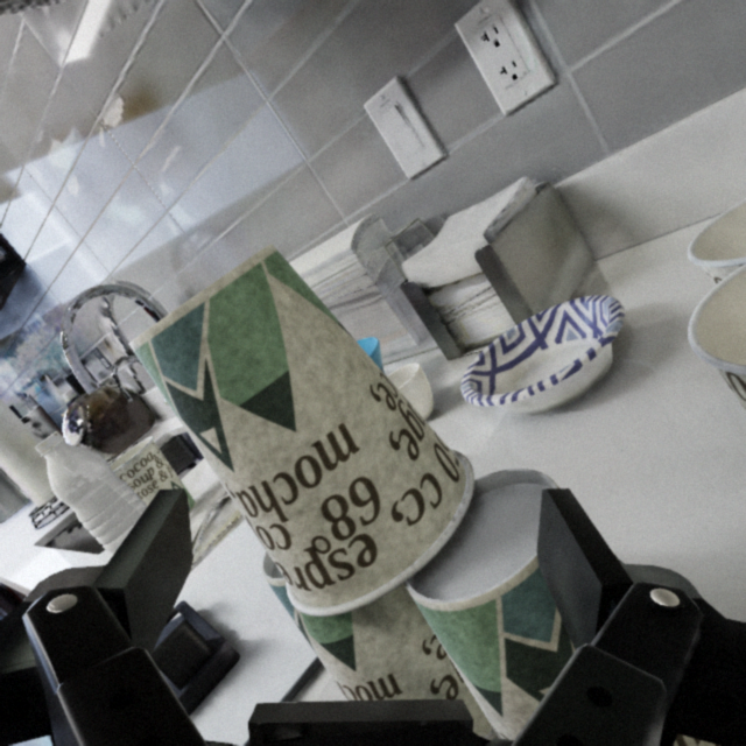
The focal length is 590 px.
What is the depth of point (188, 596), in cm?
57.8
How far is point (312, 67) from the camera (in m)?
0.796
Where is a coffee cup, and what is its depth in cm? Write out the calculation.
Pixel: (333, 527)
Endpoints: (208, 286), (411, 576)
Size in the image = sqrt((411 - 208)**2 + (576 - 286)**2) = 354 px
True size ~ 11.5 cm
Depth = focal length * true size / size in the image = 590 * 11.5 / 354 = 19.2 cm
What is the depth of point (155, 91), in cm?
99.5
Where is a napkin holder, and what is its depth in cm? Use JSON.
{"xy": [532, 260], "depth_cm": 62.6}
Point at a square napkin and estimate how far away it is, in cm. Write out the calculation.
Pixel: (436, 269)
Endpoints: (422, 287), (529, 178)
Size in the image = sqrt((529 - 422)**2 + (287 - 178)**2) = 153 px
True size ~ 16.9 cm
Depth = focal length * true size / size in the image = 590 * 16.9 / 153 = 65.2 cm
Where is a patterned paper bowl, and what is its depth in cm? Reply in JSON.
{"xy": [554, 345], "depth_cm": 55.4}
